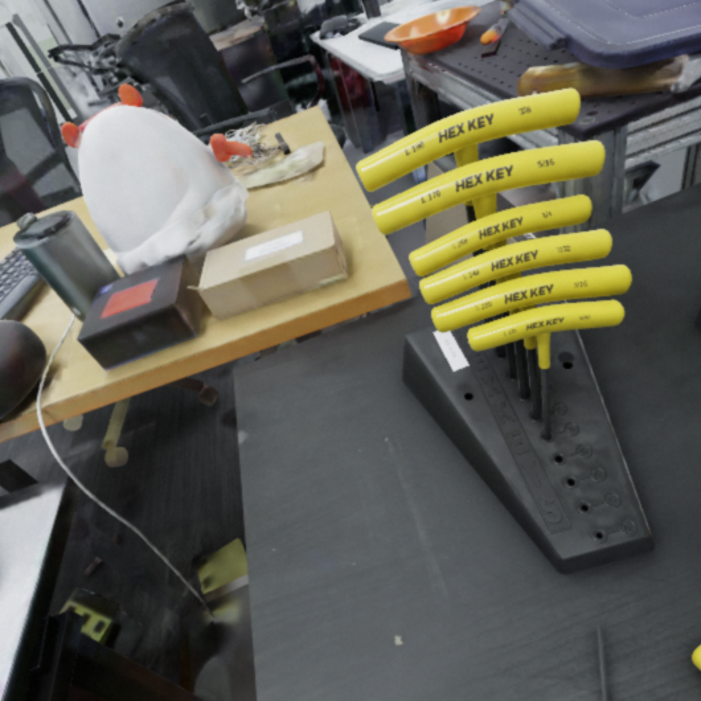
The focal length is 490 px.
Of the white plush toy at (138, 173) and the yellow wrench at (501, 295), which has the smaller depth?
The yellow wrench.
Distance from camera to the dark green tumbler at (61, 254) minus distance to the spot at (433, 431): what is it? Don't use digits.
One hundred eighty-two millimetres.
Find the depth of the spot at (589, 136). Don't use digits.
Five hundred thirteen millimetres.
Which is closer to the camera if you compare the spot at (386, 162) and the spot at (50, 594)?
The spot at (386, 162).
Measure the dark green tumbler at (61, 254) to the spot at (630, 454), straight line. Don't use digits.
Six hundred eleven millimetres.
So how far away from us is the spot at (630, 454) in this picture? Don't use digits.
Three hundred thirty-two millimetres.
